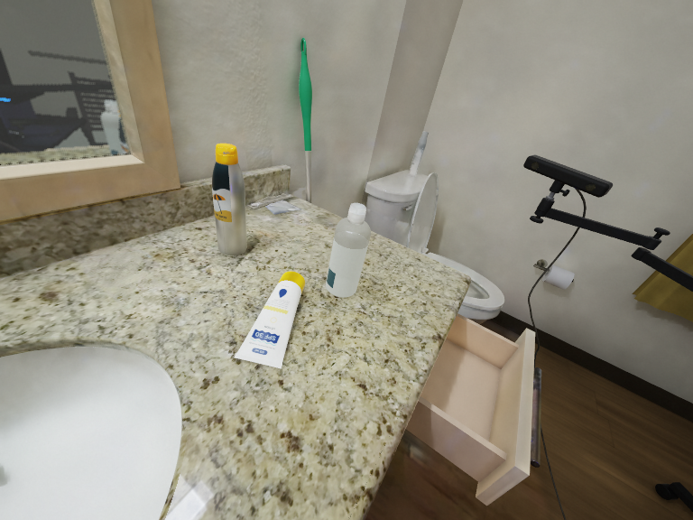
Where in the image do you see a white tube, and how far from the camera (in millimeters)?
(269,333), 373 millimeters

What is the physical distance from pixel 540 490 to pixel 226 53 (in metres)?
1.66

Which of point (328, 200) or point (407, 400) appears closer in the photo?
point (407, 400)

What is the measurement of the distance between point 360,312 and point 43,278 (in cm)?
46.9

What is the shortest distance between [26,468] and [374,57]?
119.6 centimetres

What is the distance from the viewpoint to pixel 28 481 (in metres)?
0.33

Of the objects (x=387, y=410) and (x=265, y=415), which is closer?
(x=265, y=415)

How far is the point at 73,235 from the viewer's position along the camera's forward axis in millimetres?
433

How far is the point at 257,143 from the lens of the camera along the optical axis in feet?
2.21

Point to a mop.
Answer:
[305,101]

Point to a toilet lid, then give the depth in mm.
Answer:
(416,236), 1355 mm

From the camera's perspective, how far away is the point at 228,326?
38.8 centimetres

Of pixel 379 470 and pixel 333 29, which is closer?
pixel 379 470

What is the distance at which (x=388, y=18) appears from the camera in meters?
0.88

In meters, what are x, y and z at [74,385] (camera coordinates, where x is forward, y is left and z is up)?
(0.380, 0.375, -0.174)

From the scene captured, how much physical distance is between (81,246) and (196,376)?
1.068ft

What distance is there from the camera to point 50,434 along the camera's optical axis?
36.6cm

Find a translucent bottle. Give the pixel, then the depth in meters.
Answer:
[346,239], 0.415 meters

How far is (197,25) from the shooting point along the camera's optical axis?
0.47 m

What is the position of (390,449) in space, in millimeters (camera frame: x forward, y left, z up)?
(297, -47, -204)

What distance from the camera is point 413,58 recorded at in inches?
44.58
